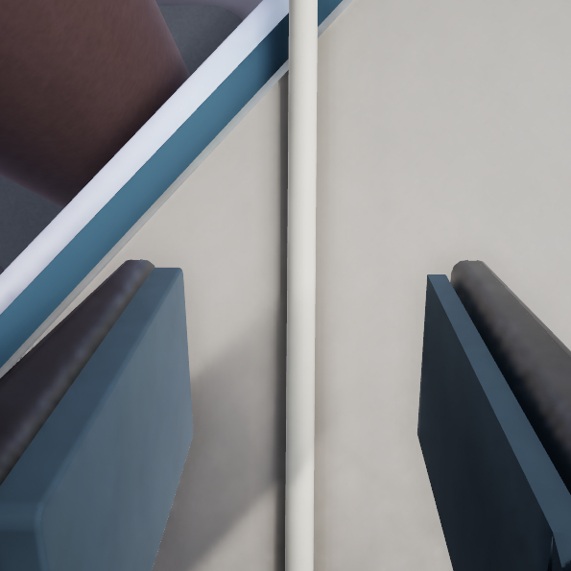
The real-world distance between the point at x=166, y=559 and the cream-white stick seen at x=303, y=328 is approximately 4 cm.
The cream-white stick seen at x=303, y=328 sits 11 cm from the camera.
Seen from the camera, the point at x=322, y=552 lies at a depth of 11 cm.
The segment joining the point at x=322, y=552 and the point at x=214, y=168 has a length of 7 cm.
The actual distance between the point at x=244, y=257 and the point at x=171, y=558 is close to 5 cm.
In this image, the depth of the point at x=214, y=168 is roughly 12 cm.
